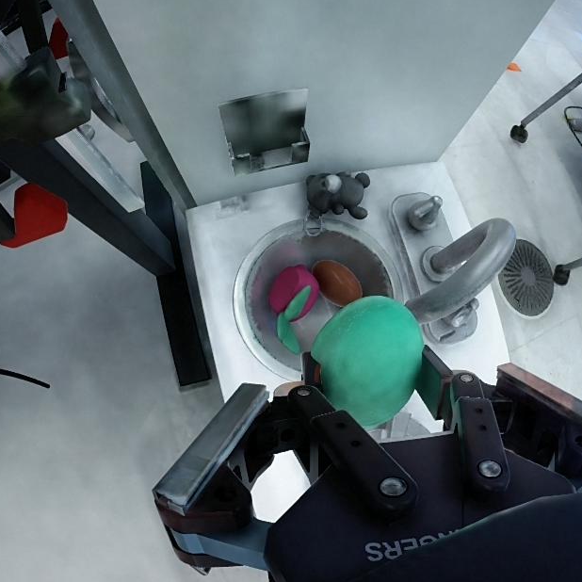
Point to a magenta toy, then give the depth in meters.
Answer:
(294,293), 0.322 meters

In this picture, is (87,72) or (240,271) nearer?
(87,72)

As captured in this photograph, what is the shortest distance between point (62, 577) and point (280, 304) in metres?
1.094

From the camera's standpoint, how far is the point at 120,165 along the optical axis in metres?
0.836

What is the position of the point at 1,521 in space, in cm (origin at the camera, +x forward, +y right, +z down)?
(59.8, -91.0, 70.7)

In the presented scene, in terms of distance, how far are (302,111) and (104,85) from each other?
14.1cm

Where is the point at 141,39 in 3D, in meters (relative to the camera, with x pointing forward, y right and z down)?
(0.134, -0.077, -0.137)

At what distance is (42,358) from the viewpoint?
0.718m

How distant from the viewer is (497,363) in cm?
30.9

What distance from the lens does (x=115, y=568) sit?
604 millimetres

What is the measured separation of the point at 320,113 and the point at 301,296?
0.513 ft

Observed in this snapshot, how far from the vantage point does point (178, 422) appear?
27.68 inches

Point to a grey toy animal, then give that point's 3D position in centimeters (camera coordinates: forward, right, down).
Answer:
[339, 186], at (30.5, 4.5, -9.7)

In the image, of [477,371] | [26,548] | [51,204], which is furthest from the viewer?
[26,548]

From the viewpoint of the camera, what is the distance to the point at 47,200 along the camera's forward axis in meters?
0.208

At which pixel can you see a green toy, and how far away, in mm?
(356, 364), 133 mm

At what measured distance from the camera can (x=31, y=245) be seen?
782mm

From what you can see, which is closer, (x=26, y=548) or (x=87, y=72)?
(x=87, y=72)

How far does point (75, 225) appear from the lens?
2.612ft

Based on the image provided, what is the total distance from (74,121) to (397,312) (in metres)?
0.195

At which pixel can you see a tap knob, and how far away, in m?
[423,210], 0.279 m
